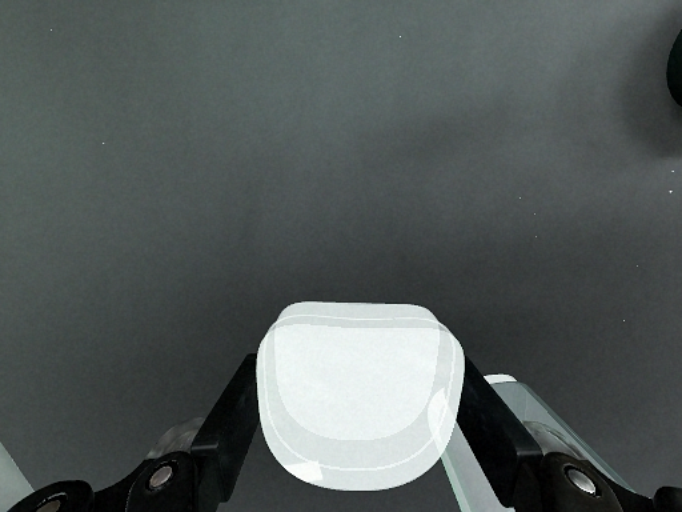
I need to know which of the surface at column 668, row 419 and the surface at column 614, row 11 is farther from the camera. the surface at column 668, row 419
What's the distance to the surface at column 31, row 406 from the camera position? 194 mm
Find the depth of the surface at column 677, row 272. 159 mm
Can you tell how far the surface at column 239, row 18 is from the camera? 128 mm
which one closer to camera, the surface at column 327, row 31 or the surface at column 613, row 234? the surface at column 327, row 31
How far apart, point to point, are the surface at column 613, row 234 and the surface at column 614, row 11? 132 mm
